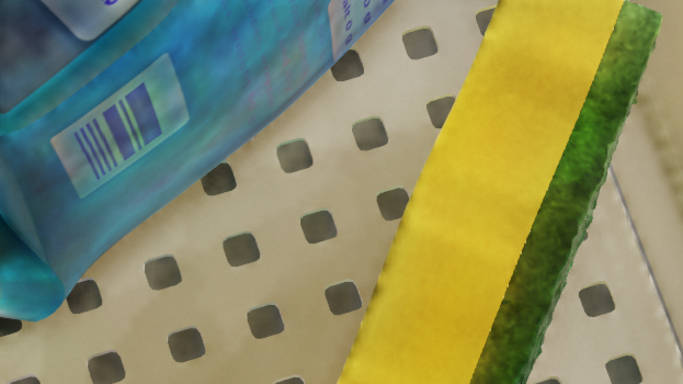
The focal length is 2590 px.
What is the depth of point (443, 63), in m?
0.539
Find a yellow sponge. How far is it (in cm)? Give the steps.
Location: (476, 194)
Opposite edges: (391, 243), (554, 307)
Span in pixels = √((554 − 391)² + (307 − 243)²) = 175 px
Real span ≈ 3.0 cm
Distance = focal length × real span / span in pixels = 2590 × 3.0 / 175 = 44.4 cm
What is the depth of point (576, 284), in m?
0.526
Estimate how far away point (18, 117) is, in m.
0.449
